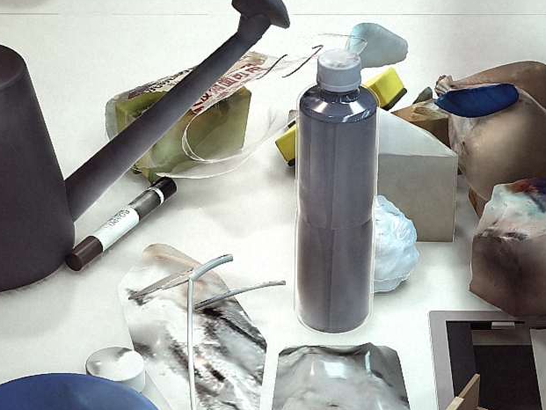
**What's the depth to the marker at (76, 263)?
A. 1.92 m
B. 2.86 m
C. 4.27 m
D. 1.29 m**
A. 1.92 m

**Camera-to-point at (18, 244) range?
A. 3.44 m
B. 1.88 m
C. 1.03 m**
B. 1.88 m

**I'd like to know the distance between the point at (228, 384) and the marker at (76, 263).
A. 0.37 m
B. 1.22 m
C. 0.20 m
D. 0.67 m**
C. 0.20 m

**Let me know whether the point at (404, 113) is farther from the camera than 0.91 m.
A. No
B. Yes**
B. Yes

**How long would a straight line from the point at (442, 118) to the point at (509, 197) be?
A. 0.16 m
B. 0.27 m
C. 0.10 m**
A. 0.16 m

**Determine whether the point at (89, 374) is located at a distance greater than 0.7 m from the camera.
A. No
B. Yes**
B. Yes

**what's the real distance the point at (18, 244) to the point at (89, 374)
A. 0.06 m
B. 0.10 m
C. 0.16 m**
C. 0.16 m

**Checking: how far is the point at (404, 113) from the point at (32, 106)?
A. 0.16 m
B. 0.34 m**
B. 0.34 m

